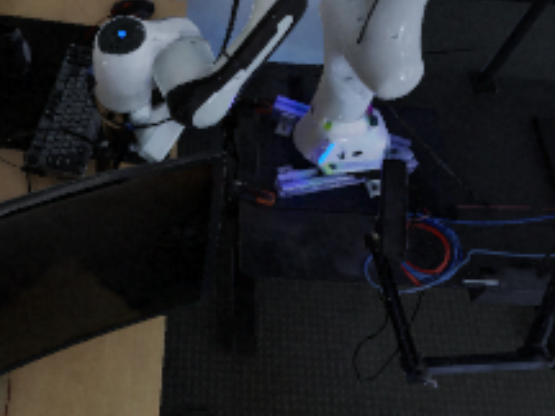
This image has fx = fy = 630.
> Looking at this photo, what's the depth of the black headphones at (11, 55)? Roughly is fine.
136 cm.
> Which is farther out, the spot at pixel (3, 214) or the spot at pixel (543, 358)?
My answer is the spot at pixel (543, 358).
> Quick check: how far is the black headphones at (11, 55) from the spot at pixel (42, 214)? Roughly is fine.
My estimate is 78 cm.
> Answer this for the image: the spot at pixel (245, 296) closer to the camera than the spot at pixel (88, 155)?
no
